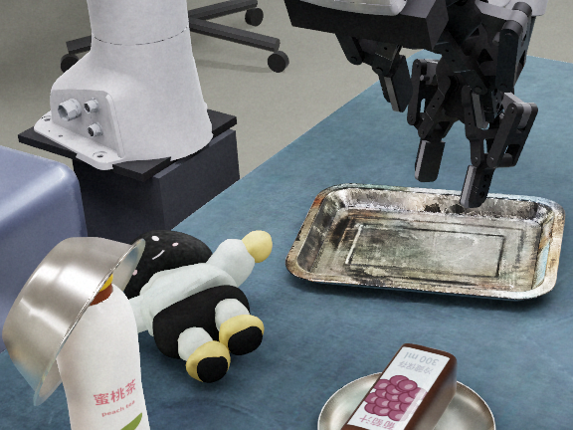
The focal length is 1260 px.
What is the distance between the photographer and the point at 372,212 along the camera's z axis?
4.312ft

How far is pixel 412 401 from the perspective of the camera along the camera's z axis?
95.6cm

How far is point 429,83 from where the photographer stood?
1113 mm

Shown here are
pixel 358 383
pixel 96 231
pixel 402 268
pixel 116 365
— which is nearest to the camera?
pixel 116 365

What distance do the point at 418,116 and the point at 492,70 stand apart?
0.31m

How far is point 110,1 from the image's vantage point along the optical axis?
136.3 centimetres

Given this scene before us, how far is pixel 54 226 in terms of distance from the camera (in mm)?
1382

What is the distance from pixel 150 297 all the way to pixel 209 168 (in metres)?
0.41

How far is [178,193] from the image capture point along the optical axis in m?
1.45

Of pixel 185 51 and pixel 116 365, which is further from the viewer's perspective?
pixel 185 51

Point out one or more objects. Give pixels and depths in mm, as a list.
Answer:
- silver bowl (55, 293): 830 mm
- silver tray (526, 228): 1267 mm

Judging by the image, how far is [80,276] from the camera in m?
0.83

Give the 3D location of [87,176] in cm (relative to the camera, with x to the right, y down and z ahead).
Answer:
(-23.7, -4.6, 149.6)

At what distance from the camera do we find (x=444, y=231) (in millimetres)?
1272

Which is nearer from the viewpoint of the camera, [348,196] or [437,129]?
[437,129]

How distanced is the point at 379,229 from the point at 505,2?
0.35 m

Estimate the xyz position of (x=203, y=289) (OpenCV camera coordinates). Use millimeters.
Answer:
(-72, 65, 1097)

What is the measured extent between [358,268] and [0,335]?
406 mm
